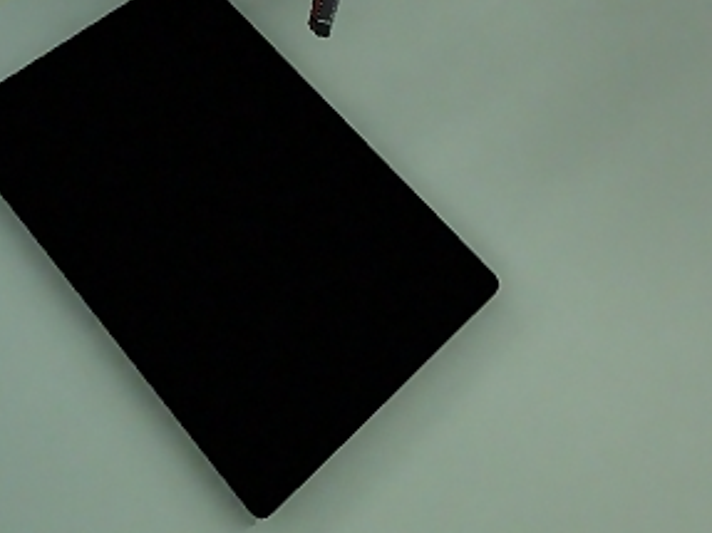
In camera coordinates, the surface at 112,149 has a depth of 51.4 cm.
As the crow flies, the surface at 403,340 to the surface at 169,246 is 9.0 cm.
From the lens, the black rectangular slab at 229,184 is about 51.4 cm away.
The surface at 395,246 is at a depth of 51.1 cm.
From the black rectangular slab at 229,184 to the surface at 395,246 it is 6.6 cm.
